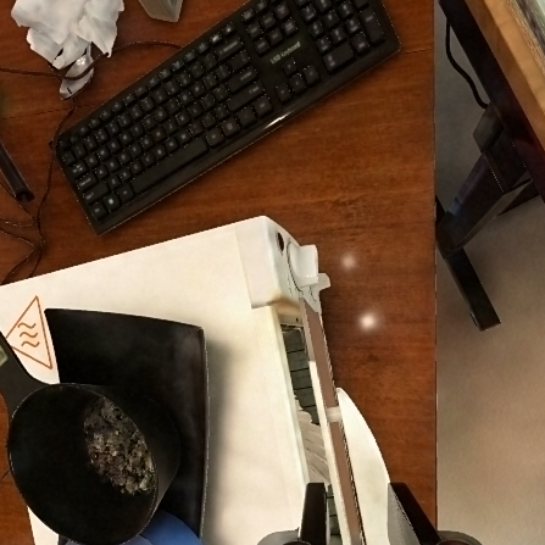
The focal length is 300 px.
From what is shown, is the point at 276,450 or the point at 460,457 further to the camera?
the point at 460,457

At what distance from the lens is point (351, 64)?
1.395ft

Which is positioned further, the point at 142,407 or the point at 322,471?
the point at 322,471

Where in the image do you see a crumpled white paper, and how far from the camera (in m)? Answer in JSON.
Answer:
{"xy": [79, 23], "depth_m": 0.525}

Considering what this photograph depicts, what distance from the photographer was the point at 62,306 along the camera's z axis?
24.4cm

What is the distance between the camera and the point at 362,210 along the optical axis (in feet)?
1.300

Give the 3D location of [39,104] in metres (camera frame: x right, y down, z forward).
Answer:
(-0.319, -0.212, 0.578)

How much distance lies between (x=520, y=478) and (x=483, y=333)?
536mm

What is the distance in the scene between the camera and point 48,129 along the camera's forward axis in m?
0.566

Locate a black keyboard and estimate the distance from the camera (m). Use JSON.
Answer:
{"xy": [159, 146], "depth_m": 0.478}

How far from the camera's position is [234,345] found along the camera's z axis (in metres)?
0.199

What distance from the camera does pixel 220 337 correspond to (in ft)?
0.666

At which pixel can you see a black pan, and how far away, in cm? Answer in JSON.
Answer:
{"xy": [62, 495], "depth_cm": 17.0}

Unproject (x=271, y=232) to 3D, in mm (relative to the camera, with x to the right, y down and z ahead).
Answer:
(3, -19, 217)

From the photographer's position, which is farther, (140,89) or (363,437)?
(140,89)

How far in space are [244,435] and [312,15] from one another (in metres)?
0.473

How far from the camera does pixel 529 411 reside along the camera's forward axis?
2.737 ft

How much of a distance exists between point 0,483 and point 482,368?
49.34 inches

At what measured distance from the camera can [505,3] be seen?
0.431 metres

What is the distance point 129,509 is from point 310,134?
43.0 centimetres
